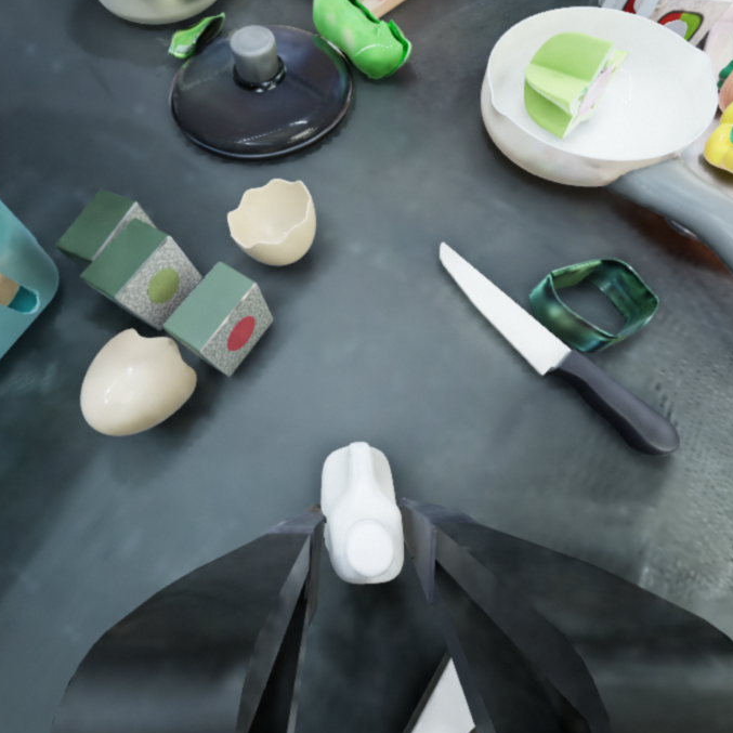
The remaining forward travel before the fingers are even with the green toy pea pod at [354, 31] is one hundred forty-eight millimetres.
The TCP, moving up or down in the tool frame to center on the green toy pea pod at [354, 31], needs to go two hundred thirty-three millimetres up.
